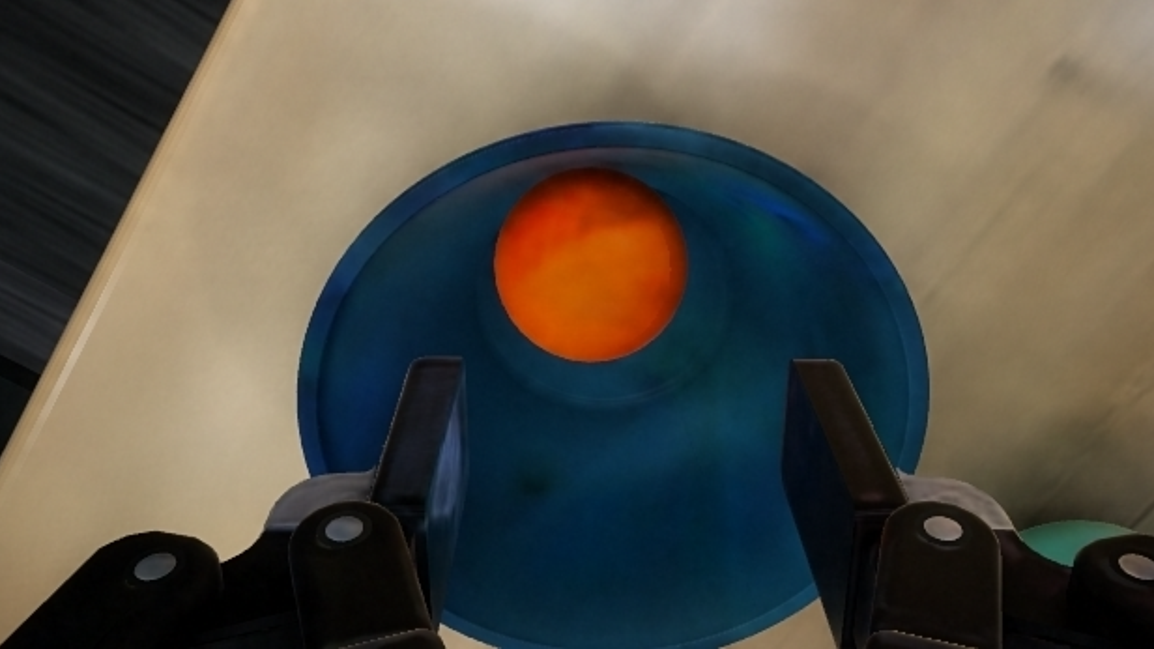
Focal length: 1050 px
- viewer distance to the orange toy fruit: 191 mm
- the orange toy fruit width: 36 mm
